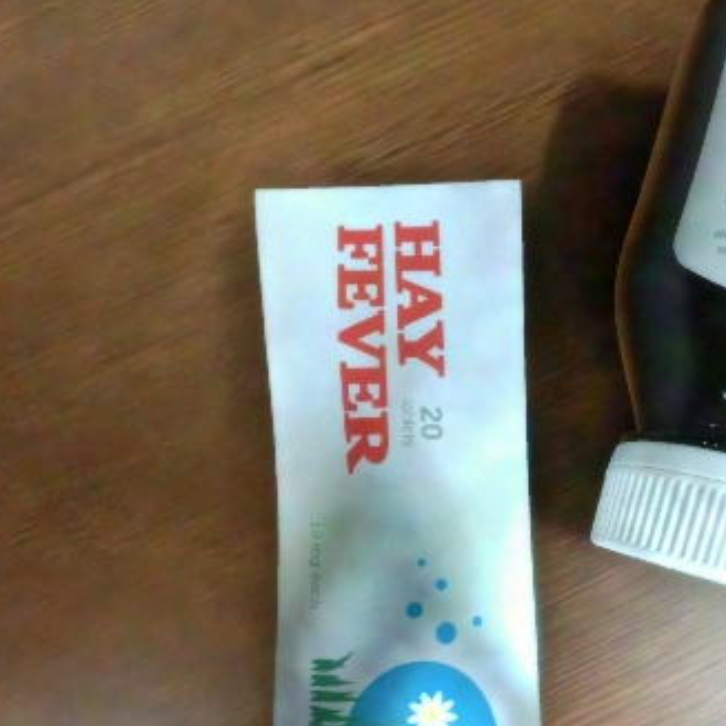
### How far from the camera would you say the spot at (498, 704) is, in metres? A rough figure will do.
About 0.06 m

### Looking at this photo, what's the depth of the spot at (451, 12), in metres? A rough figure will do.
About 0.13 m

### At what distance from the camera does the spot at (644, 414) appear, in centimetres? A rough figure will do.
About 8 cm

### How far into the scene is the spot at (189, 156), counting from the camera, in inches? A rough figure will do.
About 5 in

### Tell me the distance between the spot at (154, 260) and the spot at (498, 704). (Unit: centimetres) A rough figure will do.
About 13 cm

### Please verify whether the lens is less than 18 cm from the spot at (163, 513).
Yes

